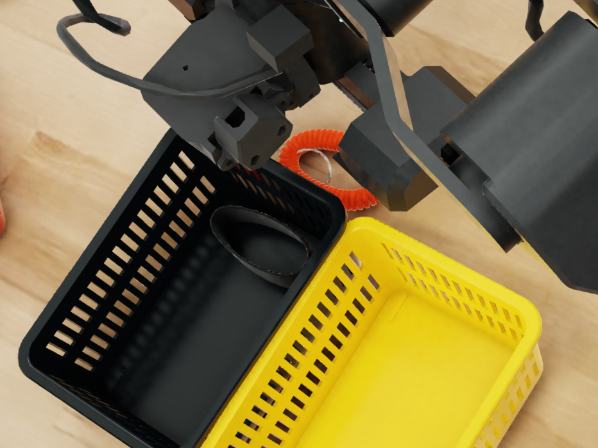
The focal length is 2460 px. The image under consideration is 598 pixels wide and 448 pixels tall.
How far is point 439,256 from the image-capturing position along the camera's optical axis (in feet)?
3.737

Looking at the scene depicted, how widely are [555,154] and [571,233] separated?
2.9 cm

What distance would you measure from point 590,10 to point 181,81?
31.5cm

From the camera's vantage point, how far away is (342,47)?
111.3 cm

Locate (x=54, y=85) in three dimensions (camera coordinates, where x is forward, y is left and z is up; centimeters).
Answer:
(131.7, 13.1, 7.4)

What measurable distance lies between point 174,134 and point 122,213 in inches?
1.84

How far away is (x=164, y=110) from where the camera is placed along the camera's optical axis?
3.642 feet

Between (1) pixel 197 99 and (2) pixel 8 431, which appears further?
(2) pixel 8 431

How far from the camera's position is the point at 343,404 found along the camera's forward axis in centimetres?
119.4

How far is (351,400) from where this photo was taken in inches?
47.00

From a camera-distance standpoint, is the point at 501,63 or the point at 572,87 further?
the point at 501,63

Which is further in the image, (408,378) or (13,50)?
(13,50)

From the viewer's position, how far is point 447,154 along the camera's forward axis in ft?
2.743

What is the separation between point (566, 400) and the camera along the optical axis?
3.807 feet

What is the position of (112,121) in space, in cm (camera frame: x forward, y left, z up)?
(129.7, 9.8, 5.4)

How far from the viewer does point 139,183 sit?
3.959 ft

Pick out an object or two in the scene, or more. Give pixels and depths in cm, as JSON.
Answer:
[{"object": "dark ring", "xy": [218, 223], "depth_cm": 123.6}, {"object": "black basket", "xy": [187, 363], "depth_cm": 122.8}, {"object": "yellow basket", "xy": [380, 389], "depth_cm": 119.1}]

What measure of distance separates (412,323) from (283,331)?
0.252 feet
